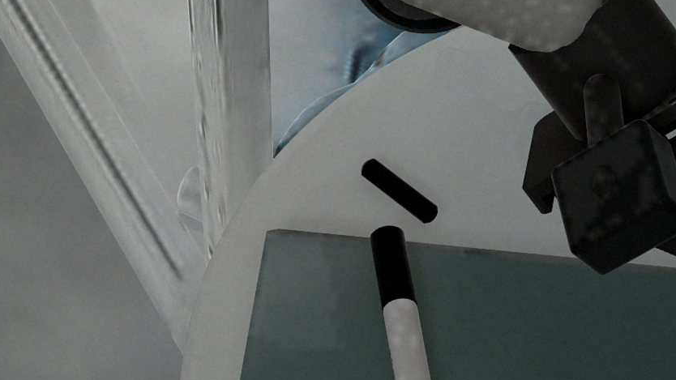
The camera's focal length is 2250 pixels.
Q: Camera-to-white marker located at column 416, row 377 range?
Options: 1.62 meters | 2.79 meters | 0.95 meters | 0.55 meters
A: 0.95 meters
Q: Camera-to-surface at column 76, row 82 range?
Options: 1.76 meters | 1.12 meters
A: 1.76 meters
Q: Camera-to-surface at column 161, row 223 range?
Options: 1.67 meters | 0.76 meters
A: 1.67 meters
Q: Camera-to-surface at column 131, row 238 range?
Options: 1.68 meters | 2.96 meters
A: 1.68 meters
